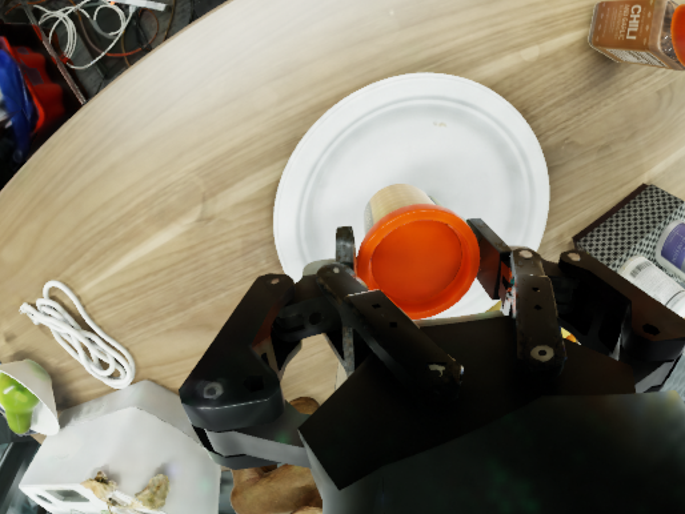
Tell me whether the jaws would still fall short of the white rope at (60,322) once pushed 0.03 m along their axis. Yes
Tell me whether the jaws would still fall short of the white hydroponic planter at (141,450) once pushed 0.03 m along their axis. No
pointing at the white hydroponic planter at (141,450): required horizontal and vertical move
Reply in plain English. Roughly 0.217 m left and 0.229 m down.
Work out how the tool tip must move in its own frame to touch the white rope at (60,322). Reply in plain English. Move 0.303 m left, 0.128 m down and 0.074 m forward.
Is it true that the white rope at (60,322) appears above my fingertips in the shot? No.
